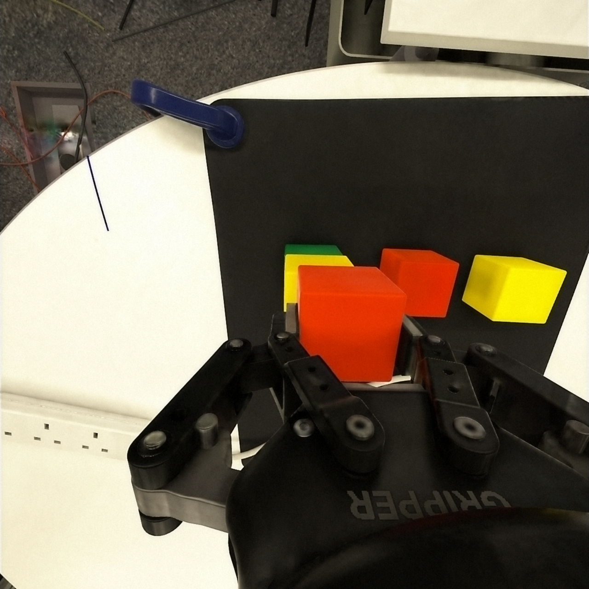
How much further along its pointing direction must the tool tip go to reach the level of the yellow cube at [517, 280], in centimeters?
Roughly 7.4 centimeters ahead of the tips.
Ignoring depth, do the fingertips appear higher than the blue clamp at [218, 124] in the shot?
No.
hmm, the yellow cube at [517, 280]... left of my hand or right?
It's right for the yellow cube at [517, 280].
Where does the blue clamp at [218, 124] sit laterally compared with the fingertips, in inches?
For the blue clamp at [218, 124]: 3.3 inches left.
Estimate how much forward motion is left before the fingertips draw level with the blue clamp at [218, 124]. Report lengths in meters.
Roughly 0.095 meters.
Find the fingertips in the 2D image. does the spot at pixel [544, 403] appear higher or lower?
In the 2D image, the spot at pixel [544, 403] appears lower than the fingertips.
